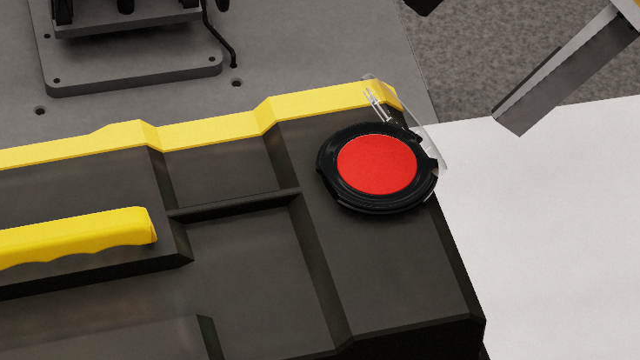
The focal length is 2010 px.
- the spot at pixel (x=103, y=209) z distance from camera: 967 millimeters
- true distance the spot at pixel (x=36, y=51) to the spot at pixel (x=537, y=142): 662 millimeters
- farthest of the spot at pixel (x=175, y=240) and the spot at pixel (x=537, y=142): the spot at pixel (x=537, y=142)
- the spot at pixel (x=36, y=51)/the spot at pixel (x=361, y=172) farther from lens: the spot at pixel (x=36, y=51)
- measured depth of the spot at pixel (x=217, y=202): 973 millimeters
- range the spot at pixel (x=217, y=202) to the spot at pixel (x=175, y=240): 31 millimeters
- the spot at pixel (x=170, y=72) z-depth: 1897 millimeters
